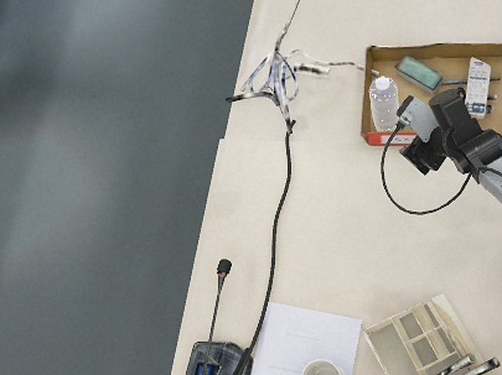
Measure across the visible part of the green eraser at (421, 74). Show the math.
Real size ~ 11.1 cm
Edges: (398, 61), (440, 85)
Size in pixels = sqrt((440 - 398)**2 + (85 - 61)**2) = 48 px
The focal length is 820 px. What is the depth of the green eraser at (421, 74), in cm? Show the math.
Depth = focal length * real size / size in pixels = 820 * 11.1 / 48 = 189.6 cm
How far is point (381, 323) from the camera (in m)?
1.664
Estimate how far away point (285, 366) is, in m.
1.753
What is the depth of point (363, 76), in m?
1.866
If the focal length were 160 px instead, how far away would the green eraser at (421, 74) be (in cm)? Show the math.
Depth = focal length * real size / size in pixels = 160 * 11.1 / 48 = 37.0 cm
